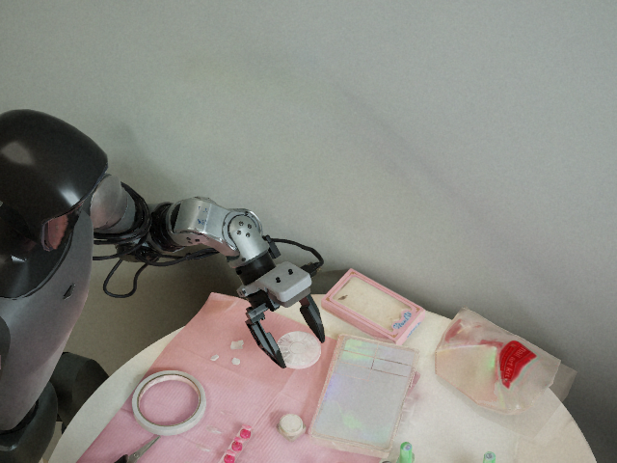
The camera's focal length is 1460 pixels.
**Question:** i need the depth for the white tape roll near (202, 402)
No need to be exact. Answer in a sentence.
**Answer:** Along the camera's viewing axis, the white tape roll near (202, 402) is 189 centimetres out.

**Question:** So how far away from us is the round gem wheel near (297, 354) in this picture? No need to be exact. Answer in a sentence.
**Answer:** The round gem wheel near (297, 354) sits 188 centimetres from the camera.

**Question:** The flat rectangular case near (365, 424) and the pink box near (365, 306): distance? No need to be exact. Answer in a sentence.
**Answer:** The Euclidean distance from the flat rectangular case near (365, 424) to the pink box near (365, 306) measures 20 centimetres.

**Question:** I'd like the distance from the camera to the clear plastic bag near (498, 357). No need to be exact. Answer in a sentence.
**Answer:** The depth of the clear plastic bag near (498, 357) is 187 centimetres.

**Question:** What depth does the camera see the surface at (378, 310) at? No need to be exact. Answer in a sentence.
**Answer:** The picture puts the surface at (378, 310) at a depth of 198 centimetres.

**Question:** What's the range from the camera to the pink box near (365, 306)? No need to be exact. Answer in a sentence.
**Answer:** The pink box near (365, 306) appears at a camera distance of 198 centimetres.

